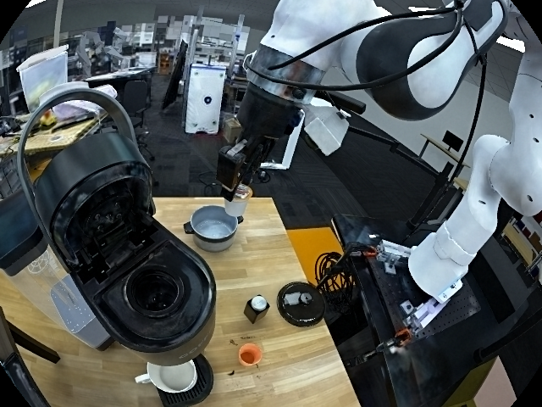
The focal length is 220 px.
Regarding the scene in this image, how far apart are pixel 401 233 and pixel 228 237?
0.594m

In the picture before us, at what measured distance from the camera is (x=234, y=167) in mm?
251

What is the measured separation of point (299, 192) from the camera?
2.232 metres

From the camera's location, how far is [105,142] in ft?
0.391

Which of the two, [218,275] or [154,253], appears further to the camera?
[218,275]

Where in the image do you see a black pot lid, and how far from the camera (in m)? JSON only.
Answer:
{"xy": [299, 299], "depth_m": 0.454}

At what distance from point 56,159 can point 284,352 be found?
0.472 m

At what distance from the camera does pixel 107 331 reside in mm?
119

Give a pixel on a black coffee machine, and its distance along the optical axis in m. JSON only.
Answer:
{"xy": [141, 281], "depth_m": 0.171}

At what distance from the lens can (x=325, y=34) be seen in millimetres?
168

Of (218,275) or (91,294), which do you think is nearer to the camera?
(91,294)

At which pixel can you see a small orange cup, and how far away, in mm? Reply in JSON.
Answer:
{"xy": [247, 352], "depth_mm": 357}

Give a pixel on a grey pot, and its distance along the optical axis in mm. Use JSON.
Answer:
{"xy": [210, 225], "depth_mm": 604}

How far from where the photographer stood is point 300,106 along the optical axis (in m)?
0.229

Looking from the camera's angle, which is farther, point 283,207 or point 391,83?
point 283,207

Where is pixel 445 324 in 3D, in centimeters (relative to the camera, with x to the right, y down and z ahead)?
(46.2, 32.0, 37.9)

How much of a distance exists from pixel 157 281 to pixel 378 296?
18.81 inches

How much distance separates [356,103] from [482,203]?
41.4 cm

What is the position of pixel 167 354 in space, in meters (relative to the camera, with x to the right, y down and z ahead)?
(-0.085, 0.124, 0.133)

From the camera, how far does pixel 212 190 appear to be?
1.940m

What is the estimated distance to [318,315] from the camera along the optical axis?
44.2cm
